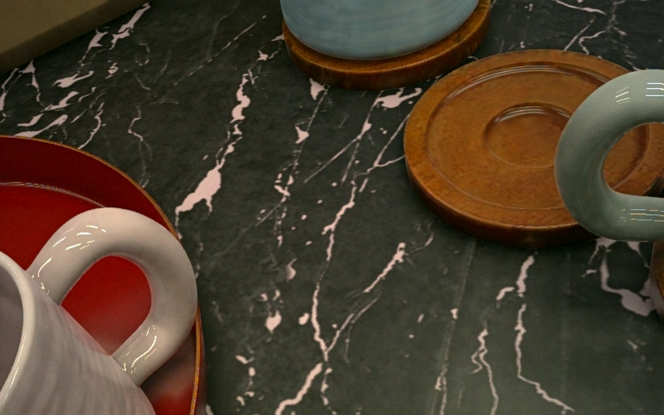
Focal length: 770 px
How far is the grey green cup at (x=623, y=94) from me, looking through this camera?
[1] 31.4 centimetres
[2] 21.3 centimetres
2
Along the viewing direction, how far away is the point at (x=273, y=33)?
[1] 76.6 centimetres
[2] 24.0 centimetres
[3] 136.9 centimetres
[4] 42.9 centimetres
4
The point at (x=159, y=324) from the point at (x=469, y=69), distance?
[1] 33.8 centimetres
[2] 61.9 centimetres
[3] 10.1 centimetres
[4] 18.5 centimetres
4
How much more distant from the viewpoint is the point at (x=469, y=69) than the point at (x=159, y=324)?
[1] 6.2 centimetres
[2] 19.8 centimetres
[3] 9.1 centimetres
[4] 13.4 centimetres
3
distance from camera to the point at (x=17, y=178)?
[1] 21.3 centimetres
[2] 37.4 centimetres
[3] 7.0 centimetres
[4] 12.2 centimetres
2
